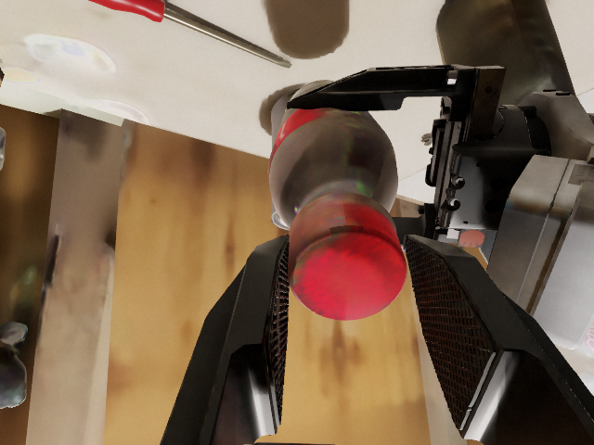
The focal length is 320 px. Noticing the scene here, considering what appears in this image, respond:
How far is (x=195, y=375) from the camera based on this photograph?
0.056m

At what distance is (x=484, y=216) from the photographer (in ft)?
0.437

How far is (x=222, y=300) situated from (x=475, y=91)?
0.120 m

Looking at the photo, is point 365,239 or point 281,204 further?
point 281,204

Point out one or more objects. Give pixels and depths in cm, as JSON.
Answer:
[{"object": "red handled screwdriver", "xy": [150, 11], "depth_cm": 23.7}]

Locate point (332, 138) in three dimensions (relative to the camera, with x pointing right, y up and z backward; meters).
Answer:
(0.014, 0.033, -0.122)

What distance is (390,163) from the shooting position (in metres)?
0.129

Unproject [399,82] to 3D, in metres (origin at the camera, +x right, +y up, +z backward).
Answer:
(0.044, 0.060, -0.135)

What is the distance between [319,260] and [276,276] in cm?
1.9

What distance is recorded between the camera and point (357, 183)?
111mm

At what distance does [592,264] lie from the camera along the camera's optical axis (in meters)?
0.075

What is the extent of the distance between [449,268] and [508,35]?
0.225 meters

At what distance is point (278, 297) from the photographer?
0.070 m

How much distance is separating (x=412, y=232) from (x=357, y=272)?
10.1cm

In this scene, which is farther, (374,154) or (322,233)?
(374,154)

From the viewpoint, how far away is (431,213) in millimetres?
175

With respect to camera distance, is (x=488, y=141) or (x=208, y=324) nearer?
(x=208, y=324)

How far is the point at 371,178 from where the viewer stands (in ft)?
0.377
